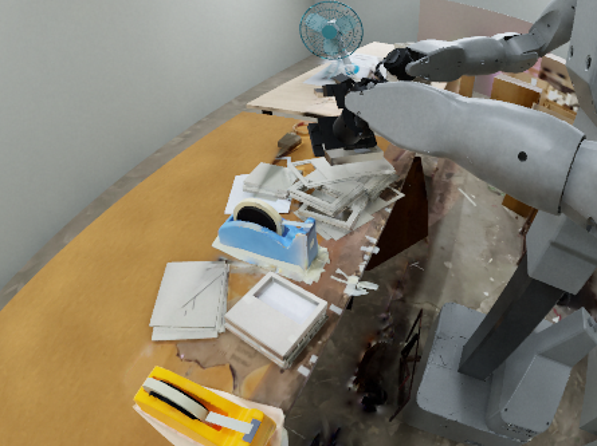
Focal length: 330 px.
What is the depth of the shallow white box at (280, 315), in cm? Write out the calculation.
True size ≈ 12.1 cm
Edges: (248, 292), (307, 334)
Apparent size = √((307 - 248)² + (334 - 292)²) = 72 px
Distance from the camera = focal length · true size / apparent size = 330 · 12.1 / 72 = 55.5 cm
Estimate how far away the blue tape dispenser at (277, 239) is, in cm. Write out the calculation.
True size ≈ 21.7 cm
Edges: (226, 220), (328, 258)
Apparent size = √((328 - 226)² + (258 - 220)²) = 109 px
Distance from the camera = focal length · true size / apparent size = 330 · 21.7 / 109 = 65.7 cm
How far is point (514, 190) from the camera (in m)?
0.285
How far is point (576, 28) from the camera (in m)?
0.345
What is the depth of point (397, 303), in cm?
157.7
